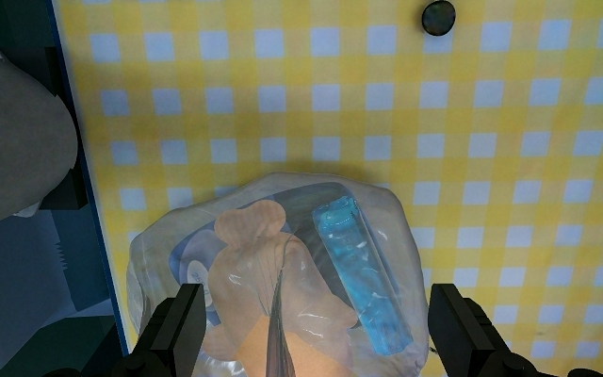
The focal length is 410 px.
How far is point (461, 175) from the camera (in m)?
0.445
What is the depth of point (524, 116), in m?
0.421
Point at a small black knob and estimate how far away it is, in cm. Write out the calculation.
Location: (442, 24)
Endpoints: (421, 18), (455, 18)
Size in the image = 455 - 421 = 34 px
Actual size ≈ 3.0 cm
Distance from the camera = focal length · actual size / size in the image = 410 · 3.0 / 34 = 36.2 cm
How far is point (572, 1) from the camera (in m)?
0.383
